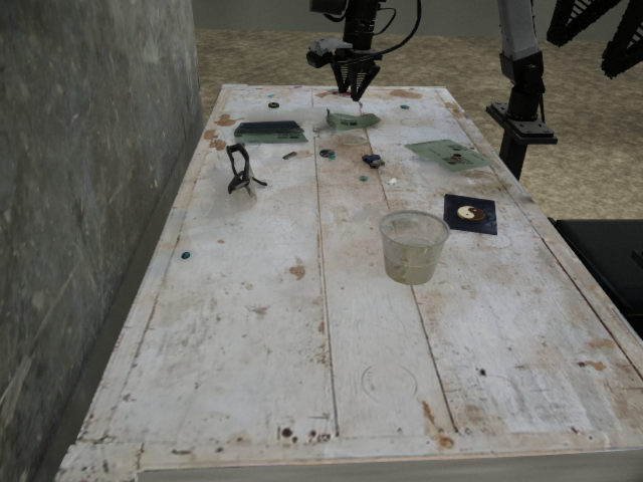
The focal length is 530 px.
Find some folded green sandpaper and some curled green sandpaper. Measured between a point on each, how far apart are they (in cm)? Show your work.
Folded green sandpaper: at (249, 134), depth ~ 109.4 cm
Curled green sandpaper: at (372, 117), depth ~ 117.1 cm
Offset across the image ~ 26.3 cm
Depth offset = 117.1 - 109.4 = 7.7 cm
Total distance = sqrt(offset across the image**2 + depth offset**2) = sqrt(26.3**2 + 7.7**2) = 27.4 cm
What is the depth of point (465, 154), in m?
1.03
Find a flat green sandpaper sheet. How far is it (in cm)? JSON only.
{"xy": [432, 149], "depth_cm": 104.6}
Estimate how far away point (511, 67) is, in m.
1.09
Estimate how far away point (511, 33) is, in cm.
105.2
